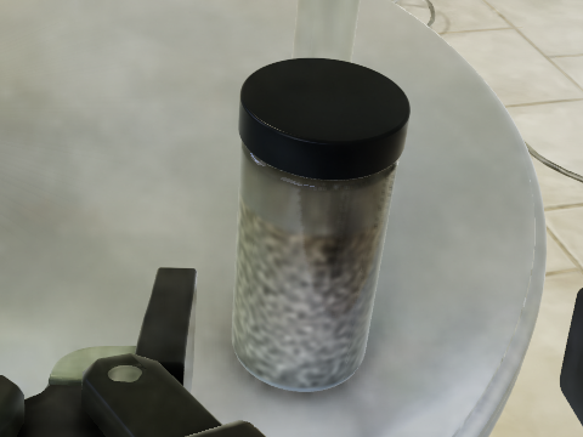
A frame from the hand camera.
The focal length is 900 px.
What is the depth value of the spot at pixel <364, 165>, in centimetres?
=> Maybe 22.3 centimetres.
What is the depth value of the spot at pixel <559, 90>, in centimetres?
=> Maybe 175.7 centimetres.
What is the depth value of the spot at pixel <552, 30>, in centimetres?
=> Maybe 197.3 centimetres.
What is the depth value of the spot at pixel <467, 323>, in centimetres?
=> Maybe 30.5 centimetres.
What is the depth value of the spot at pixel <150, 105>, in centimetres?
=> Maybe 39.9 centimetres.
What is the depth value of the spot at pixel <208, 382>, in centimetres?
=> Maybe 27.3 centimetres.
